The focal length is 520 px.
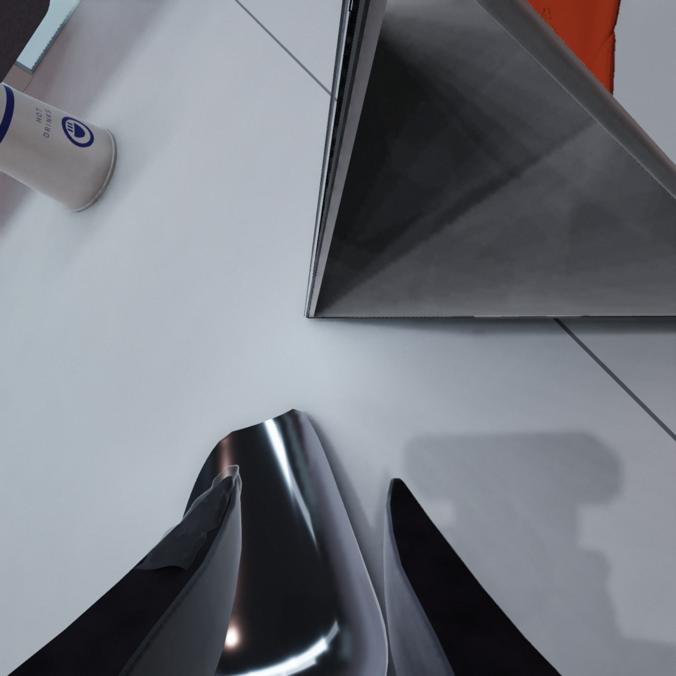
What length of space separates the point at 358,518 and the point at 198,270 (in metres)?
0.194

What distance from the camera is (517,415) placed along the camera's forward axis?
232 millimetres

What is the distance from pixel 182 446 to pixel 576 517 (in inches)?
8.94

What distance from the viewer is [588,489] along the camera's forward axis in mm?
213

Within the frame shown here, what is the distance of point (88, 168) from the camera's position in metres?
0.410

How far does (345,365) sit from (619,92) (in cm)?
21.2

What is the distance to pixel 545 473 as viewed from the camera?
22.2cm

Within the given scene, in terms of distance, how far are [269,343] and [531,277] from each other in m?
0.153

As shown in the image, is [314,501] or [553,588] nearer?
[553,588]

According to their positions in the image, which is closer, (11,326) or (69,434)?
(69,434)

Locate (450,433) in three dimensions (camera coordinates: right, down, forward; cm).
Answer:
(5.3, 4.5, 24.5)

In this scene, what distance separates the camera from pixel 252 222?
0.335 meters

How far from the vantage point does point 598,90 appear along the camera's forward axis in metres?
0.075

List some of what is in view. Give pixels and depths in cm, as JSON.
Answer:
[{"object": "paper cup", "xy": [48, 140], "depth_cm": 38.5}]

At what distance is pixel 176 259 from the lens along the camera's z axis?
366 mm

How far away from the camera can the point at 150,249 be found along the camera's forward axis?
382 millimetres

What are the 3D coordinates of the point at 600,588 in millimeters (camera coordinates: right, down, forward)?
(102, 97, 204)

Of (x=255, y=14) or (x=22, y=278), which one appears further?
(x=22, y=278)
